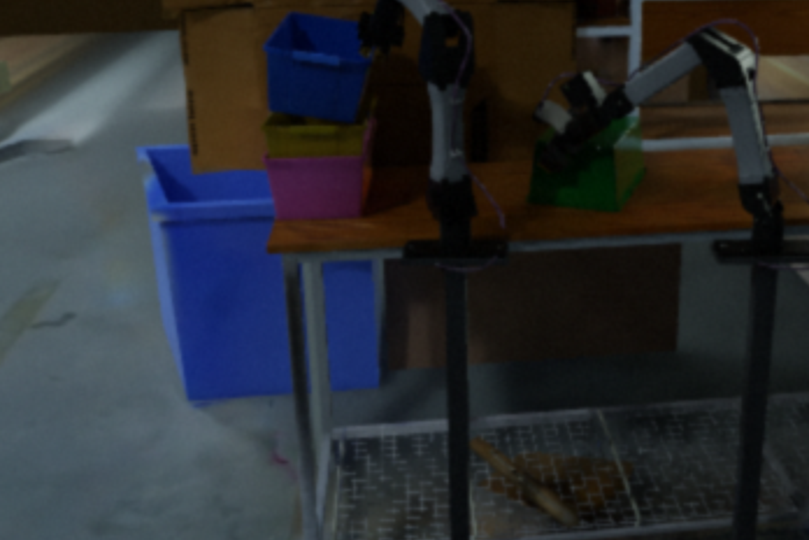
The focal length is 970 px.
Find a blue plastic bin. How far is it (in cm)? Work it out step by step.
Position in the image: (333, 75)
Endpoints: (267, 59), (369, 74)
Span in pixels = sqrt((369 - 267)^2 + (74 - 59)^2) = 103 px
Actual span ≈ 20.9 cm
Distance = focal length * actual span / span in pixels = 970 * 20.9 / 103 = 196.8 cm
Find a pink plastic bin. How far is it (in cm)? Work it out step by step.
Position in the image: (340, 185)
Endpoints: (272, 191), (371, 167)
Span in pixels = sqrt((371 - 272)^2 + (191 - 167)^2) = 102 px
Actual span ≈ 22.4 cm
Distance = focal length * actual span / span in pixels = 970 * 22.4 / 102 = 213.0 cm
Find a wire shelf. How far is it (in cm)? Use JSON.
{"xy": [666, 408], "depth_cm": 281.4}
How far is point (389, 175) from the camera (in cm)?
239.7
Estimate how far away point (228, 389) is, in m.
3.09
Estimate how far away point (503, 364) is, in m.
3.30
